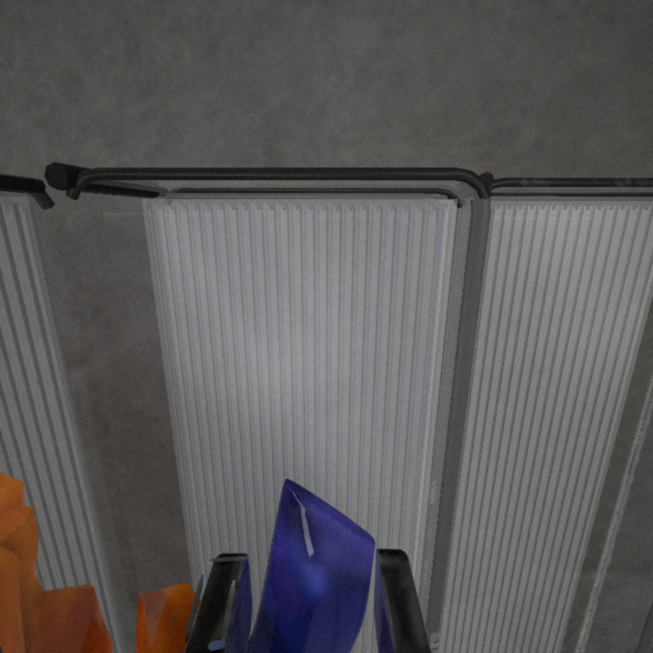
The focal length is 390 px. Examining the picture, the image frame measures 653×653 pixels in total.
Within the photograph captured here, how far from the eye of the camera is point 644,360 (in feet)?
0.445

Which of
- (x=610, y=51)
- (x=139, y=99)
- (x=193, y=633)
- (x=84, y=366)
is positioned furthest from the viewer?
(x=84, y=366)

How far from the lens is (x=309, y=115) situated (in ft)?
0.416

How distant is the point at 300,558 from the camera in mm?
113

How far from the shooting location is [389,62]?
121mm

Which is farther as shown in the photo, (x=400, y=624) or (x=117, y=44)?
(x=117, y=44)

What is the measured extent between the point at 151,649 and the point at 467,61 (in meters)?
0.187

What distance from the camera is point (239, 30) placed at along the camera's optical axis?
121 millimetres

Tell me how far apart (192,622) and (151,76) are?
153 millimetres

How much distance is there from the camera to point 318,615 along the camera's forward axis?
117mm

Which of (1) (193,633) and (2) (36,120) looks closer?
(1) (193,633)

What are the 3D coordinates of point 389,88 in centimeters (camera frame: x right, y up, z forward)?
(2.0, 7.4, 12.2)

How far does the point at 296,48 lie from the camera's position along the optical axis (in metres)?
0.123

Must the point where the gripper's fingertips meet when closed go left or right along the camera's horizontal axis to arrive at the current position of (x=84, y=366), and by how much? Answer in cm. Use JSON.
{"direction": "left", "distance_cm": 10.0}

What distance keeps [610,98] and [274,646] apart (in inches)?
7.64

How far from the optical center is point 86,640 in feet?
0.271

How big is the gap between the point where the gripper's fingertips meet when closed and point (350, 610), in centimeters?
3.7

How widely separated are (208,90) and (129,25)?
3.2 centimetres

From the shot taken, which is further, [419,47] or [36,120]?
[36,120]

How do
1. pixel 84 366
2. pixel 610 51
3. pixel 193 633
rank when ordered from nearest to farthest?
pixel 193 633 → pixel 610 51 → pixel 84 366

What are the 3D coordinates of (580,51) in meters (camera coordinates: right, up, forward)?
(0.072, 0.078, 0.112)

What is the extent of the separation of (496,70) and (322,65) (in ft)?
0.173

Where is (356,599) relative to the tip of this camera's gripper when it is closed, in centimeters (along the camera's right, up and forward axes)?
(1.2, -2.1, 2.5)

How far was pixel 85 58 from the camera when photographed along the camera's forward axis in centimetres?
13.1

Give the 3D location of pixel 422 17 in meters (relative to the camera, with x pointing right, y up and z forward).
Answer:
(0.028, 0.091, 0.116)

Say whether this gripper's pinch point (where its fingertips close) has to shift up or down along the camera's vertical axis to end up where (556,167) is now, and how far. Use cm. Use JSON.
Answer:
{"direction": "up", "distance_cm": 10.9}

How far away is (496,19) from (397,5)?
1.13 inches
